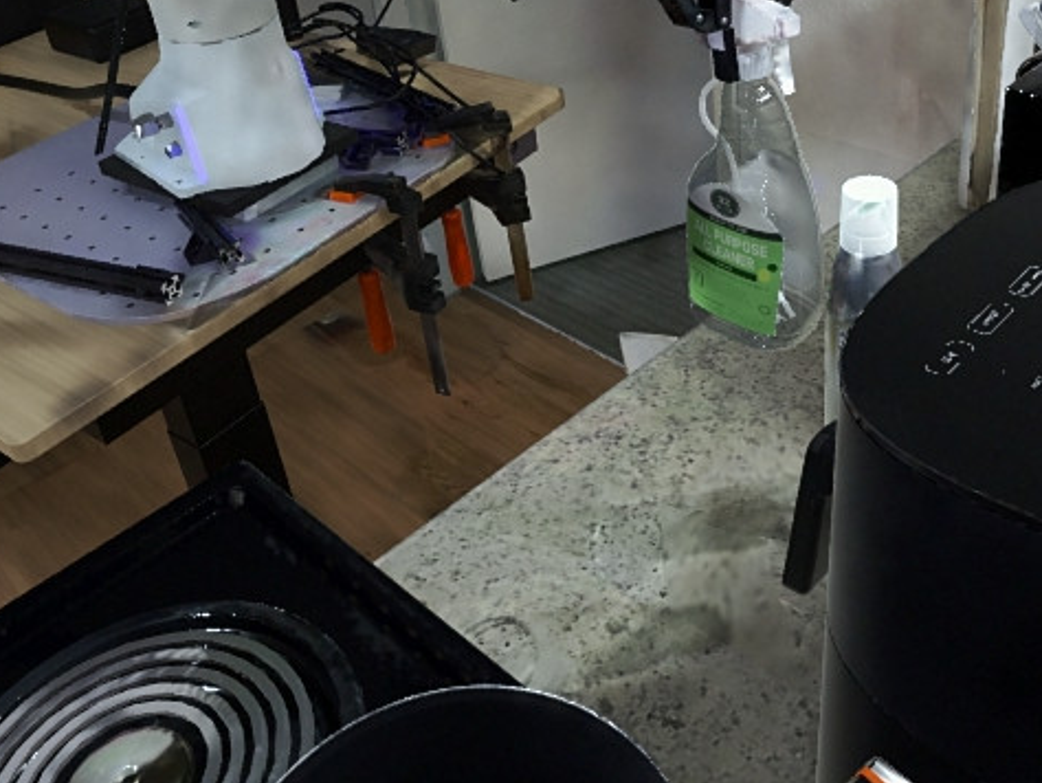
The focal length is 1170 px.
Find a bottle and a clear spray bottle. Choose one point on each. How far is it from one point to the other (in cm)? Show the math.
Bottle: at (878, 227), depth ≈ 72.4 cm
Clear spray bottle: at (783, 284), depth ≈ 85.7 cm
Gap in the image plane ≈ 5.3 cm
Depth gap = 85.7 − 72.4 = 13.3 cm
Total distance = √(gap in the image plane² + depth gap²) = √(5.3² + 13.3²) = 14.3 cm
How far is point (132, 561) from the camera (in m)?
0.740
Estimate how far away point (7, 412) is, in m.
0.913
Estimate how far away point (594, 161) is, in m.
2.588
